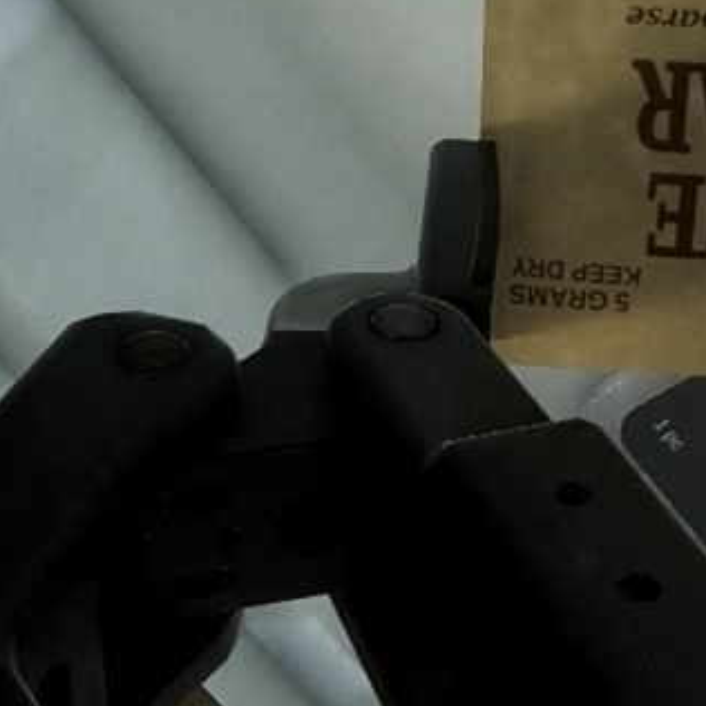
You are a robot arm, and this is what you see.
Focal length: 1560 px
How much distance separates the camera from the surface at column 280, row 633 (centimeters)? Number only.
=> 30.5
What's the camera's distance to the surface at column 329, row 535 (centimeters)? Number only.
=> 12.2
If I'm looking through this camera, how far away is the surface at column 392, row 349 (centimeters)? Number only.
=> 11.7
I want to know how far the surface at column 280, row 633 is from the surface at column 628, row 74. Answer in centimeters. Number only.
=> 17.9
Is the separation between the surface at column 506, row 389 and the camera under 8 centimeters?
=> no
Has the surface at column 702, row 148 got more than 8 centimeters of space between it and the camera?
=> yes
